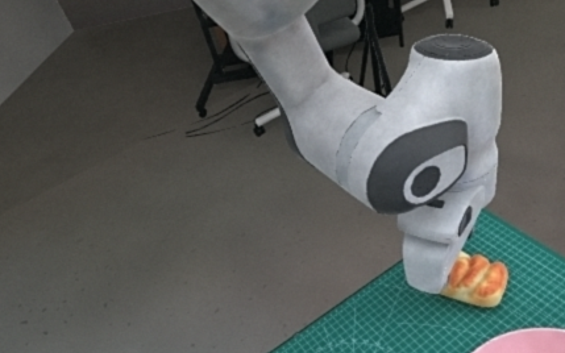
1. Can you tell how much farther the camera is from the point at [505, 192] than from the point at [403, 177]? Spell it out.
one hundred thirty-eight centimetres
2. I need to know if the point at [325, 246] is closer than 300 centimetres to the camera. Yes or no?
yes
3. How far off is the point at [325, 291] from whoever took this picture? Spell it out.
one hundred sixty-three centimetres
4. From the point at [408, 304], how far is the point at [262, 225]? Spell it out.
one hundred thirty-six centimetres
